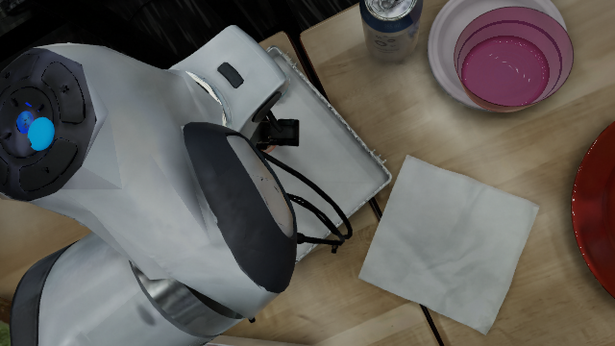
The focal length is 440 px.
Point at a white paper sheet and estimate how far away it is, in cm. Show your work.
Position in the image: (419, 252)
Edges: (381, 218), (514, 270)
Apparent size = √((514 - 381)² + (270 - 218)²) = 143 px
Actual size ≈ 16.5 cm
Distance = focal length × actual size / apparent size = 440 × 16.5 / 143 = 50.8 cm
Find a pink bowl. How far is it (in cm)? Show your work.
Position in the image: (536, 52)
Edges: (495, 8), (532, 105)
Apparent size = √((532 - 495)² + (105 - 8)²) = 104 px
Actual size ≈ 11.6 cm
Distance = focal length × actual size / apparent size = 440 × 11.6 / 104 = 49.1 cm
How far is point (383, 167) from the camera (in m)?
0.523
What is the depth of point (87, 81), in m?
0.189
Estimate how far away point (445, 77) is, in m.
0.521
